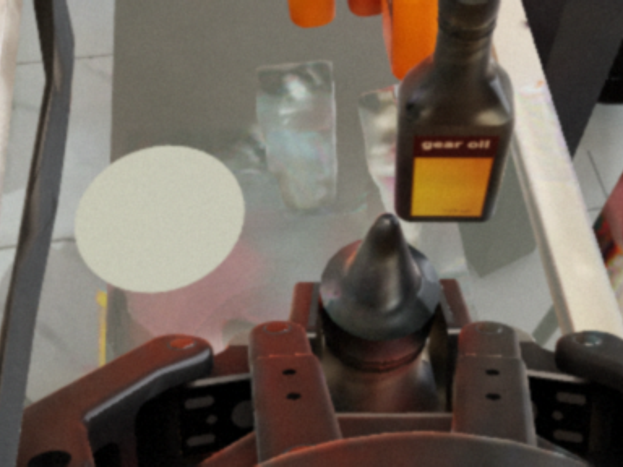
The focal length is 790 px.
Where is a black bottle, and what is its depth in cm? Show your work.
Pixel: (468, 111)
Endpoints: (395, 111), (515, 111)
Size in the image = 515 - 395 = 120 px
Actual size ≈ 5.7 cm
Depth = focal length · actual size / size in the image = 790 · 5.7 / 120 = 37.5 cm
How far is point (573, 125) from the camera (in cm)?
121.5
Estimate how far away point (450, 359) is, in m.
0.168
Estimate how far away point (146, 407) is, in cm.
15.6
